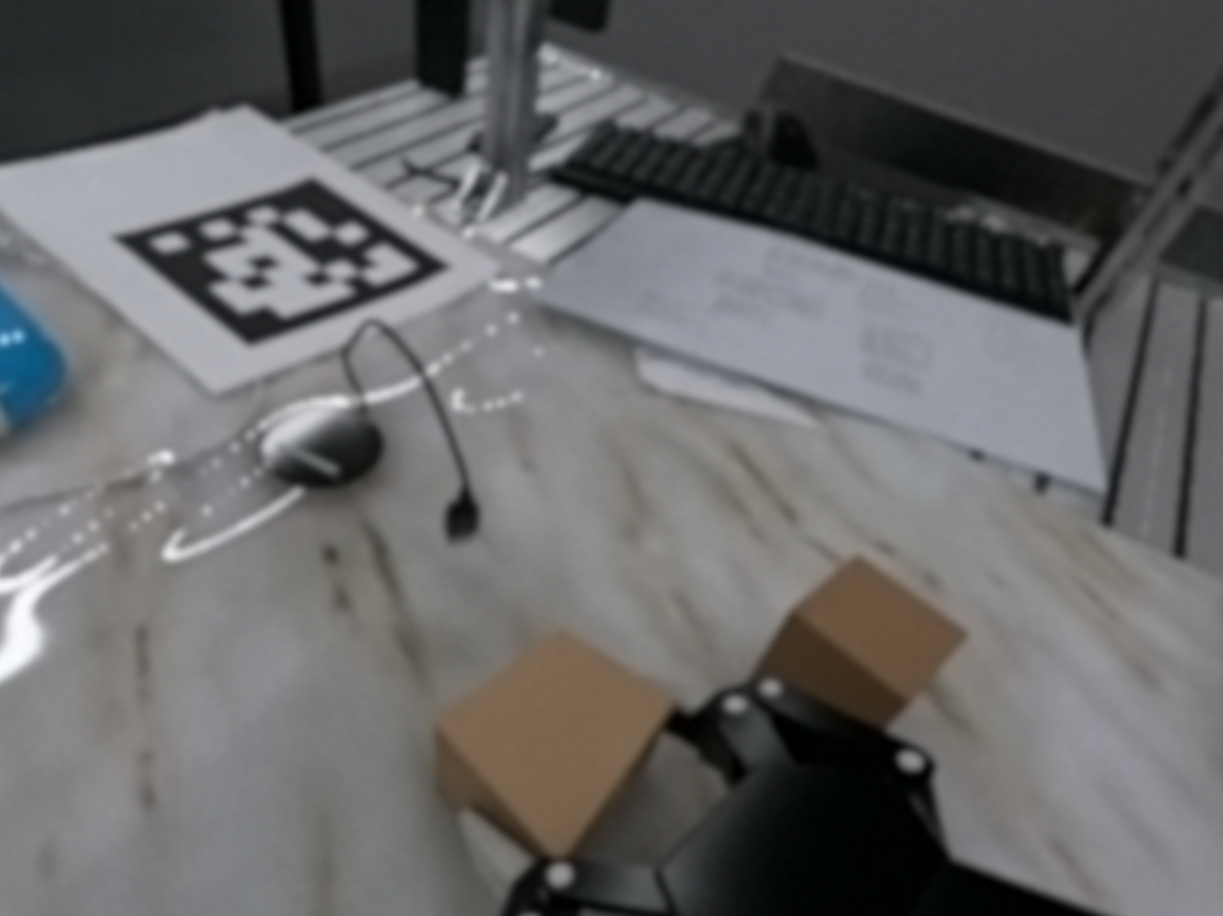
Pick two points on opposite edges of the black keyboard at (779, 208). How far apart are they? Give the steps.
True size ≈ 41.3 cm
Edges: (572, 150), (1067, 289)
Apparent size = √((1067 − 572)² + (289 − 150)²) = 514 px
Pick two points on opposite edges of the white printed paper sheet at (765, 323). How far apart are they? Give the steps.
True size ≈ 37.0 cm
Edges: (556, 271), (1093, 405)
Apparent size = √((1093 − 556)² + (405 − 271)²) = 553 px
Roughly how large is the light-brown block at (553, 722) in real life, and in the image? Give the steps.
True size ≈ 6.7 cm
Edges: (493, 819), (599, 650)
Apparent size = √((599 − 493)² + (819 − 650)²) = 199 px
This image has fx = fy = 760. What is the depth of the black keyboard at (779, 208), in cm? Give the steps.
Distance from the camera = focal length × true size ÷ apparent size = 760 × 41.3 ÷ 514 = 61.1 cm
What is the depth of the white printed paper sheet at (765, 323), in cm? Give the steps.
Distance from the camera = focal length × true size ÷ apparent size = 760 × 37.0 ÷ 553 = 50.8 cm
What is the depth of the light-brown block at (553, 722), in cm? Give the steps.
Distance from the camera = focal length × true size ÷ apparent size = 760 × 6.7 ÷ 199 = 25.6 cm
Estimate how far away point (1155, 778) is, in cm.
33.1
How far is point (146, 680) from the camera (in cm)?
30.1
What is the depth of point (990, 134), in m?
1.12
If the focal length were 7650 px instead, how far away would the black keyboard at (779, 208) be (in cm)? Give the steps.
Distance from the camera = focal length × true size ÷ apparent size = 7650 × 41.3 ÷ 514 = 614.7 cm
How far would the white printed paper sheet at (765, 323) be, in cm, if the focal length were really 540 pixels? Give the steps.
Distance from the camera = focal length × true size ÷ apparent size = 540 × 37.0 ÷ 553 = 36.1 cm
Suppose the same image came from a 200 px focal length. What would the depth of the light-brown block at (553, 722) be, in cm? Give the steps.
Distance from the camera = focal length × true size ÷ apparent size = 200 × 6.7 ÷ 199 = 6.7 cm
